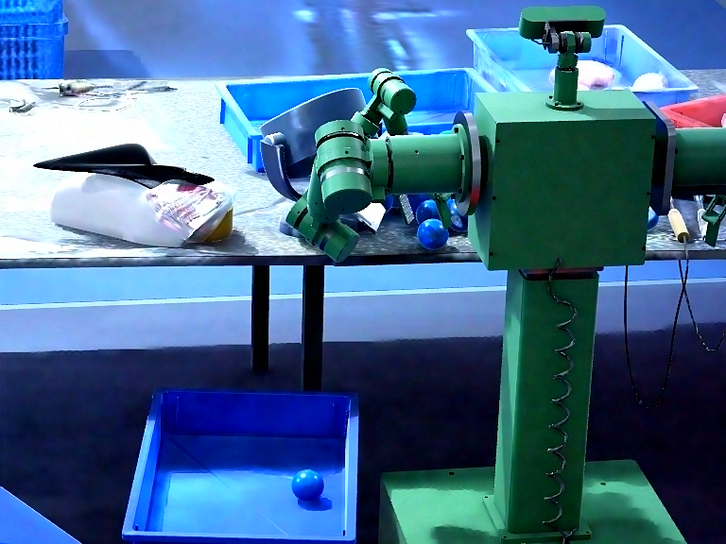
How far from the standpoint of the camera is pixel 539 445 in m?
4.20

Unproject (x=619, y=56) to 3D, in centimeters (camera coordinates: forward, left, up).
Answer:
(569.2, -66.1, 55.7)

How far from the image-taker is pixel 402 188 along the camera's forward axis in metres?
3.98

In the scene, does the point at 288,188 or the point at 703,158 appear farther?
the point at 288,188

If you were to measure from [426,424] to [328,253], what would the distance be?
1253 mm

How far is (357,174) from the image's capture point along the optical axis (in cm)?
394.2

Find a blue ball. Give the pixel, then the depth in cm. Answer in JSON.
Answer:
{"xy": [306, 483], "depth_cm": 427.9}

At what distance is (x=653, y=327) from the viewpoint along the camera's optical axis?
6.04 m

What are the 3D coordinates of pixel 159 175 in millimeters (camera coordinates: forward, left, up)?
(4446, 410, 195)

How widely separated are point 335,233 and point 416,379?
4.844 feet

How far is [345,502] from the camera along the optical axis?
13.749 feet

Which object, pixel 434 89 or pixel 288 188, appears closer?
pixel 288 188

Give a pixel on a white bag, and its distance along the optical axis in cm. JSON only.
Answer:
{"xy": [164, 214], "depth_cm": 442.9}

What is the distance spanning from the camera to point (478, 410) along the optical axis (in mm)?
5518

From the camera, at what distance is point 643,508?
4.41m

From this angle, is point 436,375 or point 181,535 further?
point 436,375

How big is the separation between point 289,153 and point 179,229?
10.75 inches

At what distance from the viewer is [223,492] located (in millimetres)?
4335

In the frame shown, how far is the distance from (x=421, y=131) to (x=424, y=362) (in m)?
0.99
